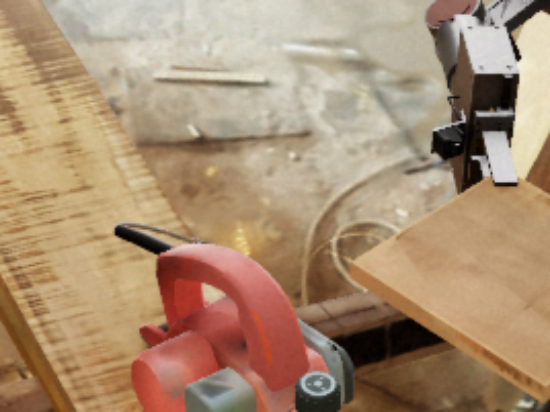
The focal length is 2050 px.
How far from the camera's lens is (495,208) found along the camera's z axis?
6.006 ft

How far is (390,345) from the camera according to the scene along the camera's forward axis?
2.023 m

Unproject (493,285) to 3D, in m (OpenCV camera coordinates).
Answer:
(0.187, 0.069, 1.743)

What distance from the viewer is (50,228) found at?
2038 mm

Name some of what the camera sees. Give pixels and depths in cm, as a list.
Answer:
- red electric planer [226, 386]: 174.4 cm

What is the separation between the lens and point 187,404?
1755 mm

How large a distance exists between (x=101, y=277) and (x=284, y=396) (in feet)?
0.987

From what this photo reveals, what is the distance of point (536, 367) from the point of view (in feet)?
5.451

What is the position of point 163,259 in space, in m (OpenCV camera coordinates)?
(-0.099, 0.047, 1.827)

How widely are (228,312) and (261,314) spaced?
10.4cm

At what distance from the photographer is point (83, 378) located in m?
1.860

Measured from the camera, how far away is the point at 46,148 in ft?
7.049

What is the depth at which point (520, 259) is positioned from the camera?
69.82 inches
